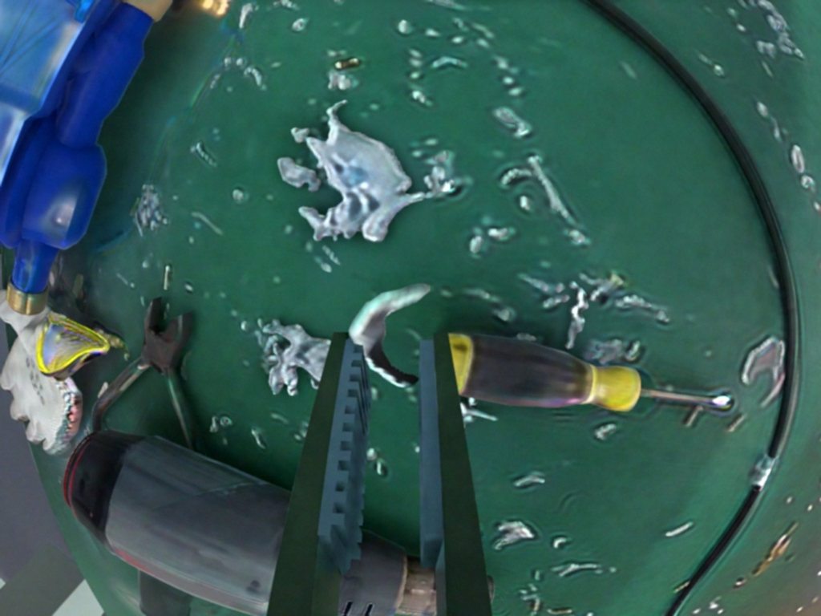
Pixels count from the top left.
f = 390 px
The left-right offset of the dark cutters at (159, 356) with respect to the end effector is 13.2 cm to the left.
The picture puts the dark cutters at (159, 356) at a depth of 18.0 cm.
